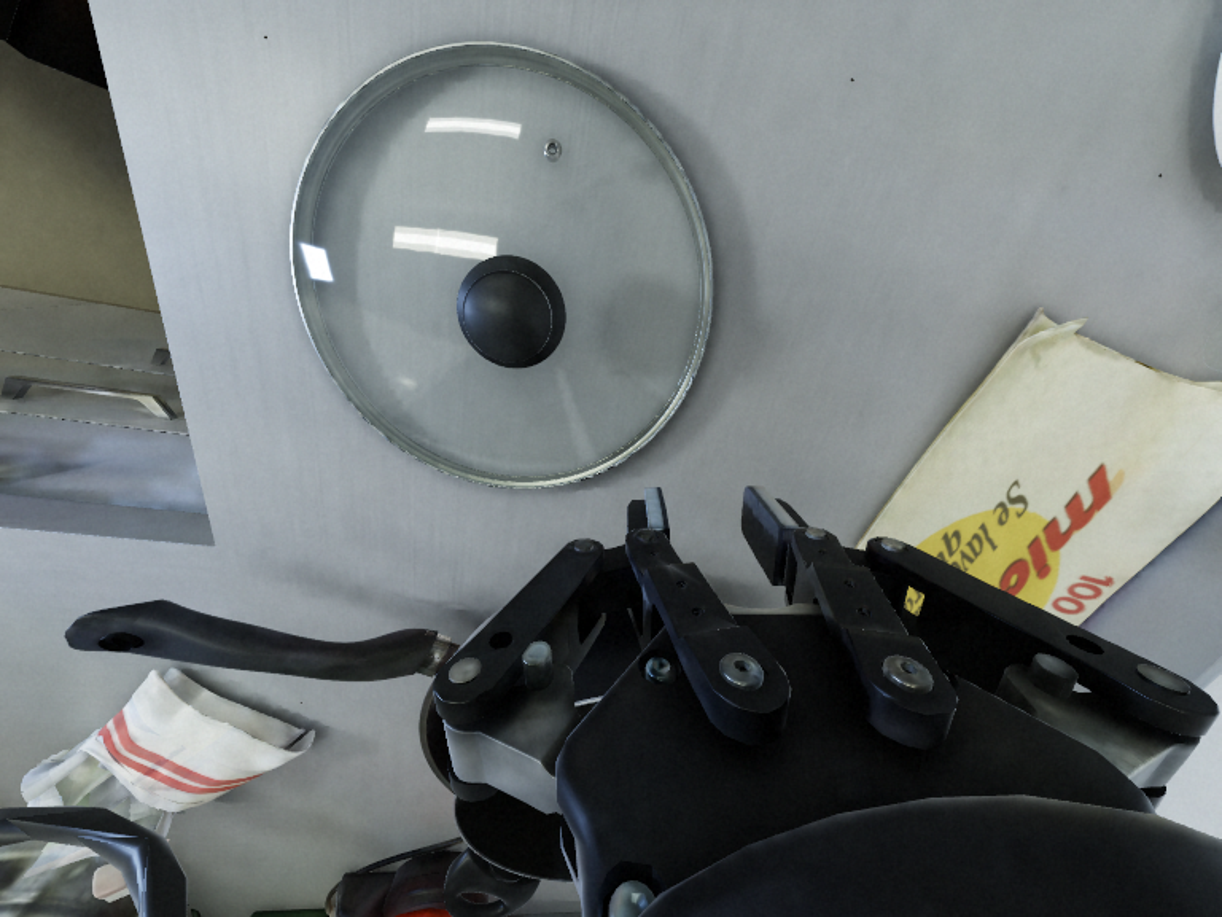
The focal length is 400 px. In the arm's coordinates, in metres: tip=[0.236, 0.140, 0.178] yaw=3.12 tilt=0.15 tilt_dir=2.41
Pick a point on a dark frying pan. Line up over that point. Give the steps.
Dark frying pan: pixel (417, 653)
Spot straight below the gripper: (646, 413)
Offset right in the image ≈ -0.174 m
Offset up in the image ≈ -0.166 m
Image right, in the arm's axes = (cos(yaw), sin(yaw)) = (cos(3.12), sin(3.12)) = (-1.000, 0.022)
Image up, in the arm's axes = (-sin(yaw), cos(yaw)) = (-0.022, -1.000)
Move = offset right × image right + offset up × image up = -0.174 × (-1.000, 0.022) + (-0.166) × (-0.022, -1.000) = (0.178, 0.162) m
New position = tip + move = (0.236, 0.140) + (0.178, 0.162) = (0.414, 0.302) m
Length of the move = √(0.178² + 0.162²) = 0.241 m
Lined up to begin with (within 0.02 m)? 0.241 ≥ 0.02, so no
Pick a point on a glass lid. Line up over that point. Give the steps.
Glass lid: pixel (532, 242)
Spot straight below the gripper: (646, 413)
Offset right in the image ≈ -0.067 m
Offset up in the image ≈ 0.104 m
Image right, in the arm's axes = (cos(yaw), sin(yaw)) = (cos(3.12), sin(3.12)) = (-1.000, 0.022)
Image up, in the arm's axes = (-sin(yaw), cos(yaw)) = (-0.022, -1.000)
Move = offset right × image right + offset up × image up = -0.067 × (-1.000, 0.022) + 0.104 × (-0.022, -1.000) = (0.065, -0.105) m
New position = tip + move = (0.236, 0.140) + (0.065, -0.105) = (0.301, 0.035) m
Length of the move = √(0.065² + (-0.105)²) = 0.123 m
Lined up to begin with (within 0.02 m)? 0.123 ≥ 0.02, so no
